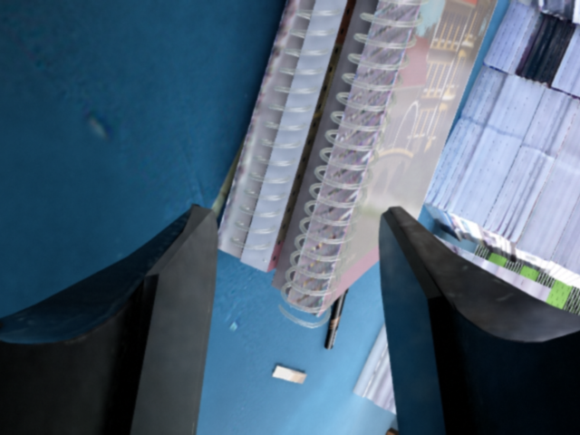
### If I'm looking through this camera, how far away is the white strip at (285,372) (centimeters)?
64.9 cm.

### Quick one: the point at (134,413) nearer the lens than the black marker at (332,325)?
Yep.

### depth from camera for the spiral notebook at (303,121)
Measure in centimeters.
35.8 cm.

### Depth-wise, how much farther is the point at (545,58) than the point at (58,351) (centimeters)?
77.7 cm.

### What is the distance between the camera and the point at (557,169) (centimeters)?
83.1 cm.

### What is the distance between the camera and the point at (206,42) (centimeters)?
30.9 cm.

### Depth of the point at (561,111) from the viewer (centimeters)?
83.5 cm.

